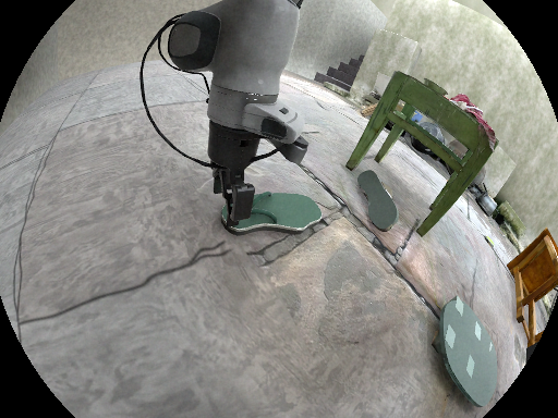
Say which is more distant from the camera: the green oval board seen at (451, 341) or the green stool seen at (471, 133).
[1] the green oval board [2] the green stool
2
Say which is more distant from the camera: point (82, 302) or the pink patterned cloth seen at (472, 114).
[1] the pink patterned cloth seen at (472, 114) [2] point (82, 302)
1
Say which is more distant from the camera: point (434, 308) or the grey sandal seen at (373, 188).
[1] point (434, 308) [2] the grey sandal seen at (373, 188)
2
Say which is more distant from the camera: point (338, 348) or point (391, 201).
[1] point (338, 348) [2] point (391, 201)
2
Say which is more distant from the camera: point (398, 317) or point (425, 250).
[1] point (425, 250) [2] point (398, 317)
1
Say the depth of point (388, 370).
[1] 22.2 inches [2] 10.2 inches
2
